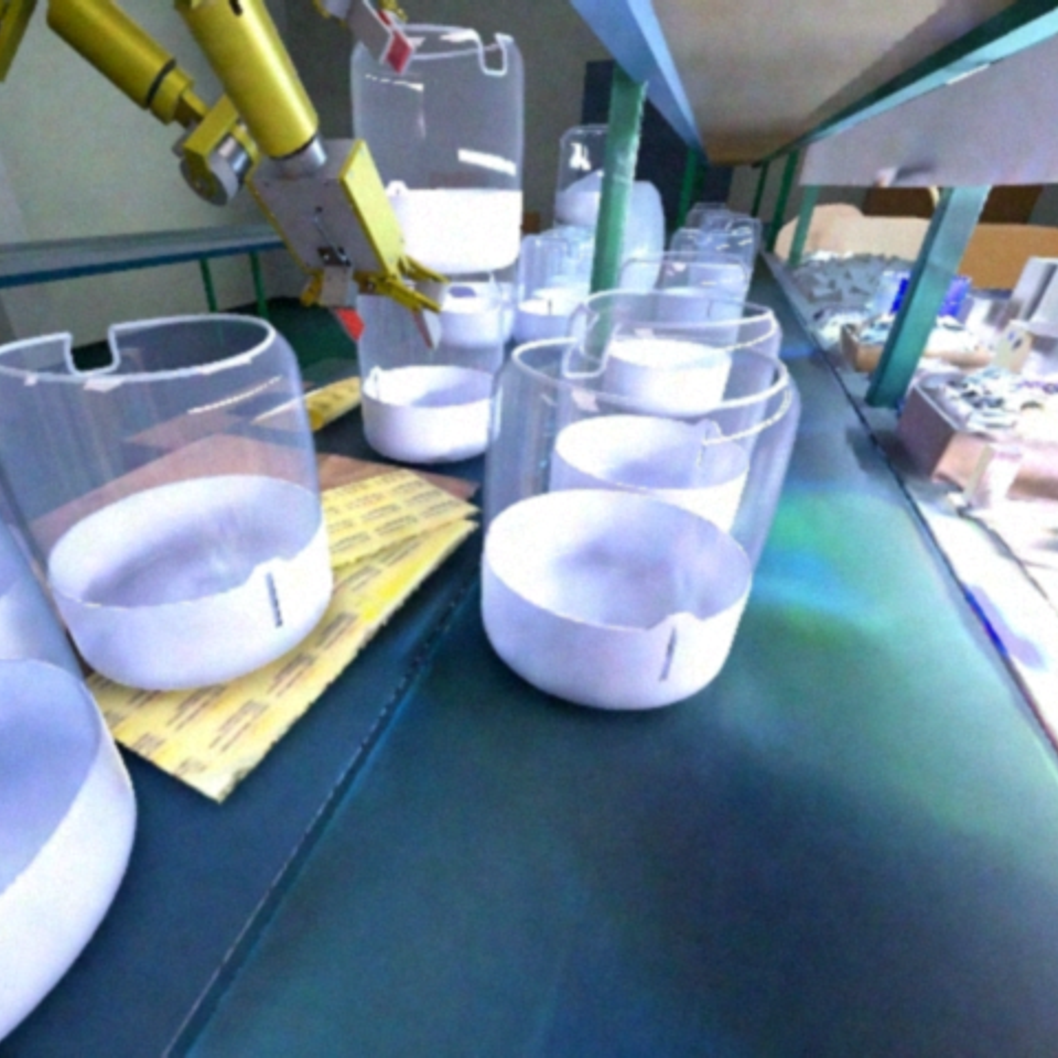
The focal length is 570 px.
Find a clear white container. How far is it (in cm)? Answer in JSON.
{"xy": [607, 565], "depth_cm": 29.8}
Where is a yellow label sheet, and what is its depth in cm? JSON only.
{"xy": [404, 514], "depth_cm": 54.5}
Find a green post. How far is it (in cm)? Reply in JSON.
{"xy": [613, 236], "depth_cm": 87.7}
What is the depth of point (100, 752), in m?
0.254
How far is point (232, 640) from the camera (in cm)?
34.8
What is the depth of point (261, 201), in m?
0.455
